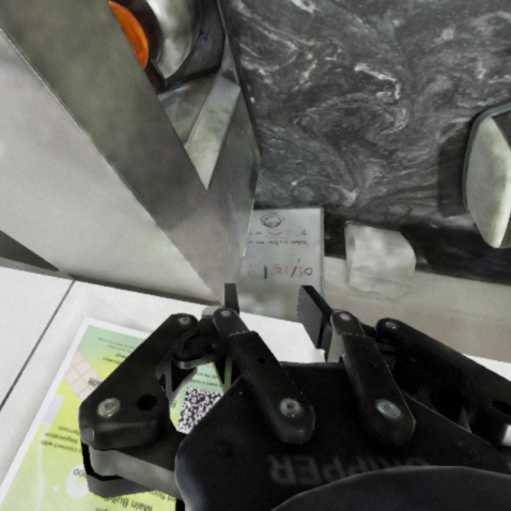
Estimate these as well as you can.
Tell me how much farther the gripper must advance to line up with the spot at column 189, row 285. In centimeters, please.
16.3
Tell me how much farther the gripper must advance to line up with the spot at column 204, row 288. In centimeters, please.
15.9
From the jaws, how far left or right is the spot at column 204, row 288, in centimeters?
left 4.8
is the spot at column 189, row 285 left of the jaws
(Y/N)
Y
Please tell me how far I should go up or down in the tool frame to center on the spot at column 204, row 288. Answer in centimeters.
down 6.4
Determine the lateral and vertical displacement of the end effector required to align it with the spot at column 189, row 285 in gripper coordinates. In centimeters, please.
left 6.7; down 6.3
